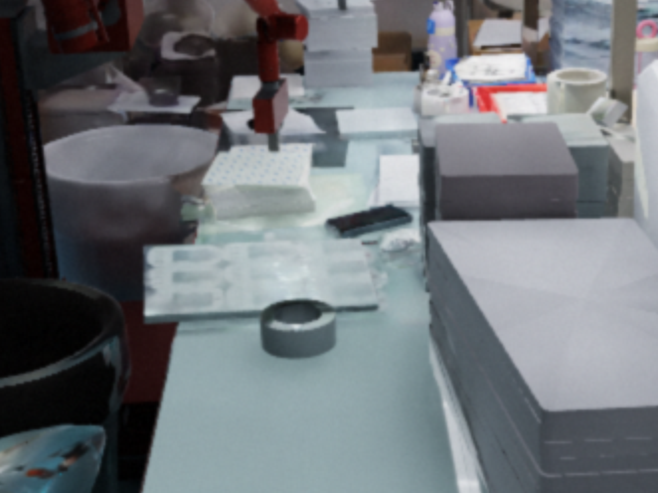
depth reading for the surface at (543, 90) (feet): 10.8
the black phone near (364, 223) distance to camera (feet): 8.7
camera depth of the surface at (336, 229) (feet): 8.6
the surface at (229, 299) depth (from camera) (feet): 7.7
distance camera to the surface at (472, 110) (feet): 10.9
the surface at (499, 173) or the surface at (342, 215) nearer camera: surface at (499, 173)
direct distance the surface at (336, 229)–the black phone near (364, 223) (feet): 0.2
